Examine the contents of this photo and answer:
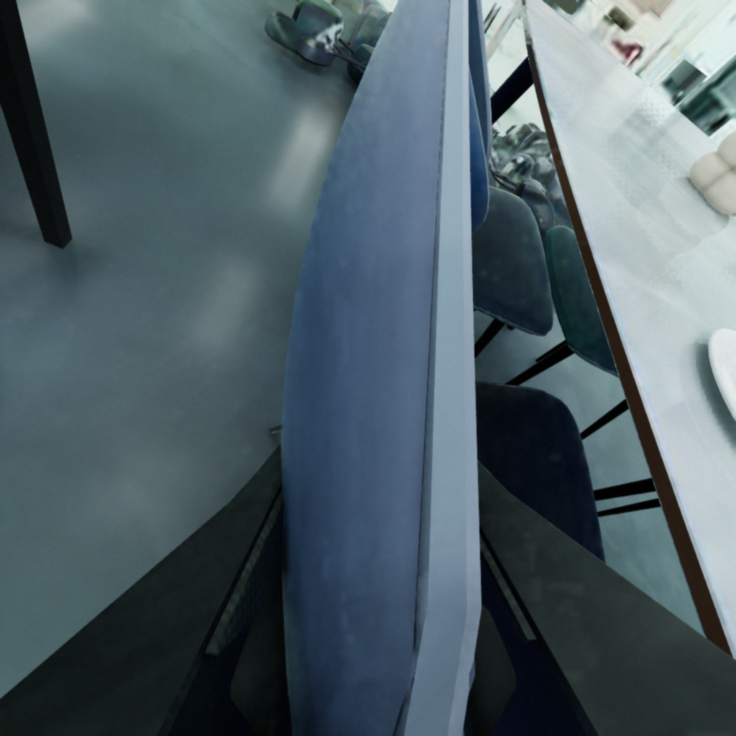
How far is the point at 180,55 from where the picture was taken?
1339 mm

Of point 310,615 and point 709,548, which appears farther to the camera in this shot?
point 709,548

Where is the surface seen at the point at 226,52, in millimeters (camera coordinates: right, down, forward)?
(-534, -1185, 1467)

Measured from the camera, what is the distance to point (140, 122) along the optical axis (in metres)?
1.12

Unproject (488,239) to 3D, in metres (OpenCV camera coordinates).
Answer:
(0.243, -0.259, 0.787)

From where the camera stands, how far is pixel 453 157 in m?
0.06

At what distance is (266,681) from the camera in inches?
2.80

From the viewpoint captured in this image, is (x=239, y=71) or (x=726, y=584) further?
(x=239, y=71)

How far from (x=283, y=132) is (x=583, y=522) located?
149.1 cm

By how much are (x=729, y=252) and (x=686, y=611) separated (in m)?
1.26

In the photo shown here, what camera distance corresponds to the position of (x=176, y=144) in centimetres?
114.5

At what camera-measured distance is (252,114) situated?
1367 mm

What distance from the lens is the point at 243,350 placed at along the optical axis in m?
0.94

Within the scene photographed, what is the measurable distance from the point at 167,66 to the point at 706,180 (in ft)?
5.05

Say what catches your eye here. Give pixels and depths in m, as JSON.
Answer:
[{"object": "blue chair", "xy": [410, 490], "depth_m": 0.038}]

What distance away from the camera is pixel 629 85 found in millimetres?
726

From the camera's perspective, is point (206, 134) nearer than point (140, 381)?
No

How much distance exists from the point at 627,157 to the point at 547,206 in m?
1.44
